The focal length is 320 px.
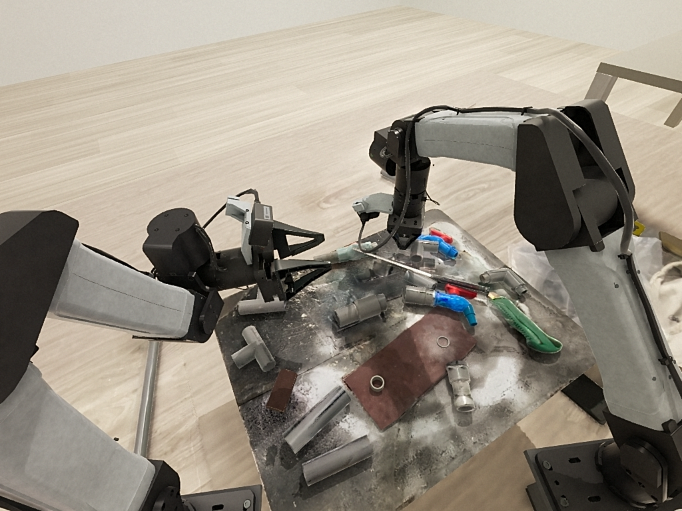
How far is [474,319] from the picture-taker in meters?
0.570

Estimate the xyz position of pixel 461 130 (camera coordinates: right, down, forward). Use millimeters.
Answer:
(148, -154, 395)

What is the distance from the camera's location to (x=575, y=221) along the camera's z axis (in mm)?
291

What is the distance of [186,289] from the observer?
14.79 inches

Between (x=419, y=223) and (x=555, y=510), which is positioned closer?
(x=555, y=510)

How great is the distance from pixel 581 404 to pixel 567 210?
0.649m

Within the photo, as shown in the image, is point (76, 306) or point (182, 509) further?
point (182, 509)

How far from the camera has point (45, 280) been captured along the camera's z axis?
194mm

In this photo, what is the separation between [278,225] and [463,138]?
274mm

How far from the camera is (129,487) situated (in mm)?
287

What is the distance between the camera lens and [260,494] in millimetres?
424

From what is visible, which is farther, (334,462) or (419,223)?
(419,223)

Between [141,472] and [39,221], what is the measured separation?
0.818 feet

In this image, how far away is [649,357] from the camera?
30.9 centimetres

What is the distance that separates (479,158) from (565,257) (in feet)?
0.481

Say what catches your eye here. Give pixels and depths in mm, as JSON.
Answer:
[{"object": "saw", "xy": [477, 288], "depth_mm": 620}, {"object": "blue valve fitting", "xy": [458, 301], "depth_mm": 586}, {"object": "grey tee", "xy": [417, 249], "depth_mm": 660}, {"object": "reddish-brown flat sheet", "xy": [407, 361], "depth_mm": 544}, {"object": "grey pipe fitting", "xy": [463, 397], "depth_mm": 476}]

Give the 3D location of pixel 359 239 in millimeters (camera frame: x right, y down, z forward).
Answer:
(33, -30, 588)

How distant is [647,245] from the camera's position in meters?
0.889
